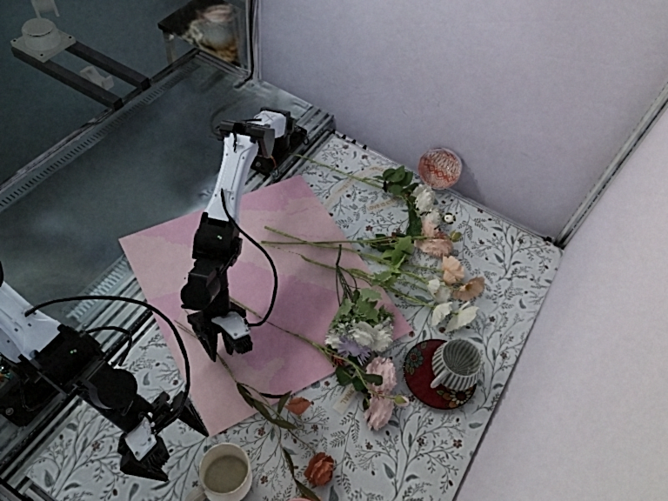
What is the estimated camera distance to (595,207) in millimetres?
1335

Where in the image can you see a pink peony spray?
(378, 378)

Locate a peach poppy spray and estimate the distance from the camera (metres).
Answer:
(450, 270), 1.344 metres

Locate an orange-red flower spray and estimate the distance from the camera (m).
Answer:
(320, 465), 1.052 m

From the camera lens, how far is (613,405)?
0.539 meters

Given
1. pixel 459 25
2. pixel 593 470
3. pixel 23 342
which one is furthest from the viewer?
pixel 459 25

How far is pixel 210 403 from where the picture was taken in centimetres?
113.7

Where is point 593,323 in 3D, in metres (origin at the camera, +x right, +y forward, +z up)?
(0.365, 0.791, -0.102)

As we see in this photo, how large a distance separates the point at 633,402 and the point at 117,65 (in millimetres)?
1615

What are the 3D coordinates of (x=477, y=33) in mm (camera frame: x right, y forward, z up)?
(318, 1250, 483)

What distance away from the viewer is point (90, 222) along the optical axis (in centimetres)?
136.0

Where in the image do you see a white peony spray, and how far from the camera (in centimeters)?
[423,197], 144.2 centimeters

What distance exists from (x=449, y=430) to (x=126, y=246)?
834mm

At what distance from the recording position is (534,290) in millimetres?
1376

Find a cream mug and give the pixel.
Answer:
[230,464]

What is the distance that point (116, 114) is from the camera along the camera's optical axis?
5.169ft

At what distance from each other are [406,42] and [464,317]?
67.5cm

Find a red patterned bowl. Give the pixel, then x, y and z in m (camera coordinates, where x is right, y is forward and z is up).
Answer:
[443,162], at (0.301, 1.551, 0.243)

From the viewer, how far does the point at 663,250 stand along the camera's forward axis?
0.660 meters

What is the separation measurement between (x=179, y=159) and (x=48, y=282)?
460 mm

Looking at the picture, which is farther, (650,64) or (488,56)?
(488,56)

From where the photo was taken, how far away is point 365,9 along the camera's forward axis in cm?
136.5

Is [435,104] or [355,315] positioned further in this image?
[435,104]
